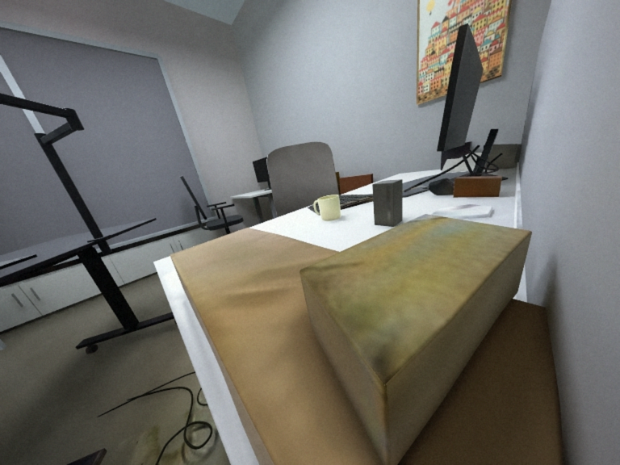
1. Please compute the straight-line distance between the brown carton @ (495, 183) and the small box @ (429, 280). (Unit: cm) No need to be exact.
Approx. 74 centimeters
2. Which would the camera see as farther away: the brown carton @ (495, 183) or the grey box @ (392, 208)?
The brown carton
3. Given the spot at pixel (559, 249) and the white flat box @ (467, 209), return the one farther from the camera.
The white flat box @ (467, 209)
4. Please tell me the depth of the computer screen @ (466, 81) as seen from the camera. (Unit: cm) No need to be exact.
Approx. 69 centimeters
